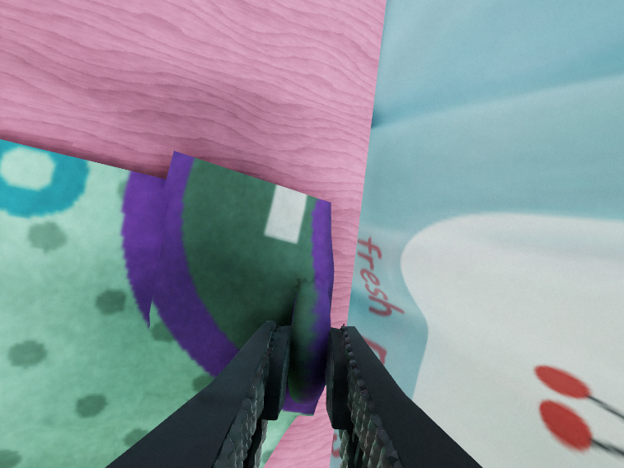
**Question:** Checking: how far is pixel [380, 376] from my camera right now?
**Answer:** about 0.061 meters

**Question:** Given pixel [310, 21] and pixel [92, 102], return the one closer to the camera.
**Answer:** pixel [92, 102]

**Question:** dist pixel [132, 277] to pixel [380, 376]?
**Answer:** about 0.080 meters

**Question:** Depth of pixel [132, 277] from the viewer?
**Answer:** about 0.089 meters

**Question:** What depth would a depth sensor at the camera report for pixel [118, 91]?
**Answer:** about 0.096 meters

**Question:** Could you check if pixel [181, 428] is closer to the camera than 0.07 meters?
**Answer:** yes

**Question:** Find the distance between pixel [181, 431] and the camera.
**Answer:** about 0.043 meters

